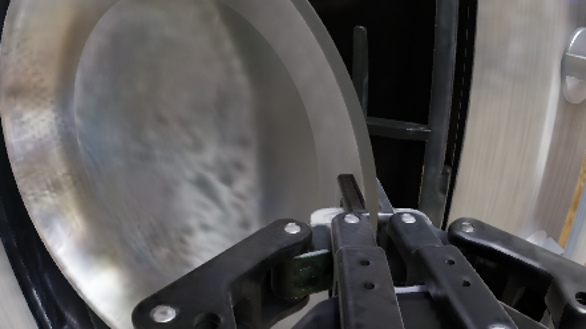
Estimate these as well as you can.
In 3D, how far are the fingertips from the stove knob near [577, 85]?
~6.5 inches
From the wrist camera view, how far is the grate near [432, 169] from the fingertips?
~4.3 inches
